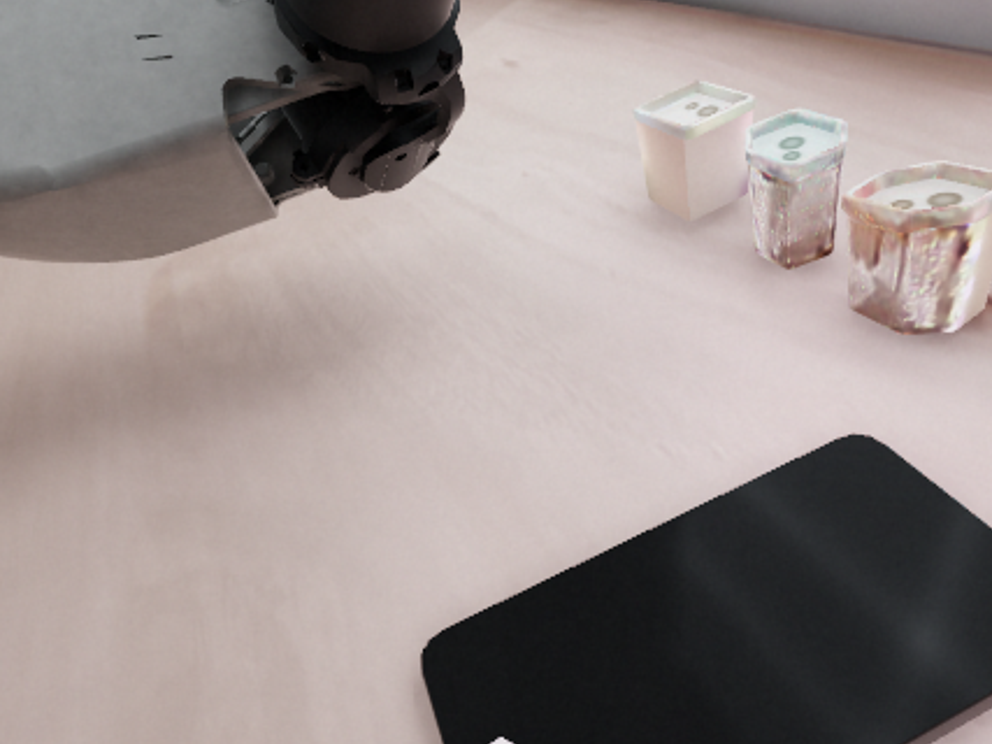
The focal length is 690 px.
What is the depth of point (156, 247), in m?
0.297
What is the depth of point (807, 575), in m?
0.177
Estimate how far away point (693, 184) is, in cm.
32.0
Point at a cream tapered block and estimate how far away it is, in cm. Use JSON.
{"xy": [693, 136], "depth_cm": 30.5}
